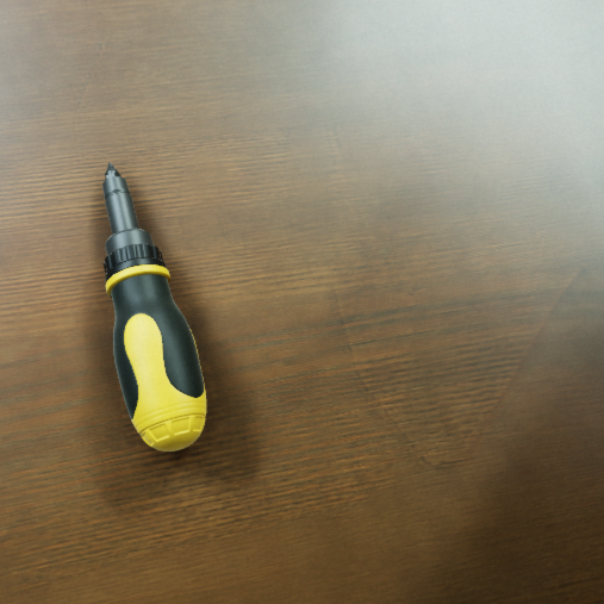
[INFO] pixel (332,435) depth estimate: 0.284 m
[INFO] closest to lens, pixel (506,109) or pixel (53,564): pixel (53,564)
[INFO] proximity winner pixel (145,341) vs pixel (300,348): pixel (145,341)
